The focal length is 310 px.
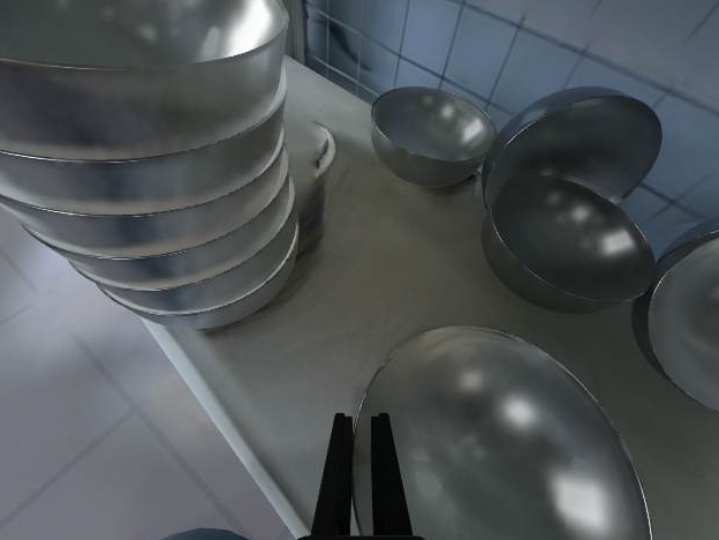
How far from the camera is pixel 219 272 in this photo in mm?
142

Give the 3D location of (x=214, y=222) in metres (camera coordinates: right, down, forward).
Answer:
(-0.056, -0.019, 0.120)

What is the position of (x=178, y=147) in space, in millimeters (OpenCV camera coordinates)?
(-53, -36, 91)

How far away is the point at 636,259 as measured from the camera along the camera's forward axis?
0.222 metres

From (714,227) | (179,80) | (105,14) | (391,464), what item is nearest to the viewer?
(179,80)

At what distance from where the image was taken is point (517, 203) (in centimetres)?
25.9

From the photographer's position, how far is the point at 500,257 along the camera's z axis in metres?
0.210

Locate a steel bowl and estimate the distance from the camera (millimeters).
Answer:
(573,270), 247 millimeters

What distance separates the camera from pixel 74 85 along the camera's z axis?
6.7cm

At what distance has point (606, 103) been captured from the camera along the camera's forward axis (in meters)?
0.209

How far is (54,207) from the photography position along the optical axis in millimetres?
98

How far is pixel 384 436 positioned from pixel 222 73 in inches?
5.05

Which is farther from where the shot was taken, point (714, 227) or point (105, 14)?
point (714, 227)

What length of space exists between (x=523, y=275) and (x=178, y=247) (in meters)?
0.194

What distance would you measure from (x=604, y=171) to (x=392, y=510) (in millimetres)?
291

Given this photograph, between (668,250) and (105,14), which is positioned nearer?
(105,14)

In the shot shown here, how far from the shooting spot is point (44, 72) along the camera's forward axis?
64 millimetres

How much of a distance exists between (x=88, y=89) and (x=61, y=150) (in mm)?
22
